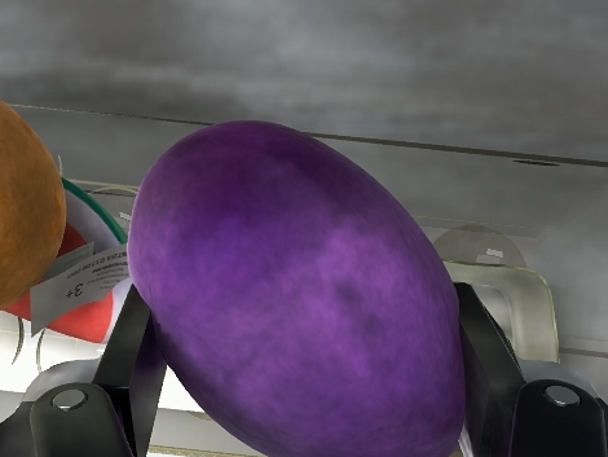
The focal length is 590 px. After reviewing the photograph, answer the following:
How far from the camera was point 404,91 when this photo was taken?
9.79 inches

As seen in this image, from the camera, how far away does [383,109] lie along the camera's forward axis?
10.44 inches

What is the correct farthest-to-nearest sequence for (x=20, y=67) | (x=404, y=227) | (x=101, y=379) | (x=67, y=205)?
(x=20, y=67) → (x=67, y=205) → (x=404, y=227) → (x=101, y=379)

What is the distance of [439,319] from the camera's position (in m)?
0.111

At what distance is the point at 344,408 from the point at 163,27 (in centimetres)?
16.9

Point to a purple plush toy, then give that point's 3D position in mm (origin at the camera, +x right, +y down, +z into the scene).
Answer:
[333, 303], at (5, 13, 100)

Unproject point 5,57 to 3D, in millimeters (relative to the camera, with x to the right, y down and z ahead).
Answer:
(-128, -73, 248)

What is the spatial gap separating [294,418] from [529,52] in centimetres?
16.8

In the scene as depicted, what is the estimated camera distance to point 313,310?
0.329 ft

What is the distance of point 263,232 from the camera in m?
0.105

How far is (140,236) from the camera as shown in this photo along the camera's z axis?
0.382ft

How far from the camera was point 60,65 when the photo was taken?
251 mm

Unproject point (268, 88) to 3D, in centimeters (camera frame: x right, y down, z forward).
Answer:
(-1.6, -6.0, 25.6)

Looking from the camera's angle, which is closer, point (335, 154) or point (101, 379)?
point (101, 379)

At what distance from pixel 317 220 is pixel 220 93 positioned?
173 millimetres

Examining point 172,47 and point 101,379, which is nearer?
point 101,379

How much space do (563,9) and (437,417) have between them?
145 millimetres

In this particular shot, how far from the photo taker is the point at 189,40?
8.88 inches
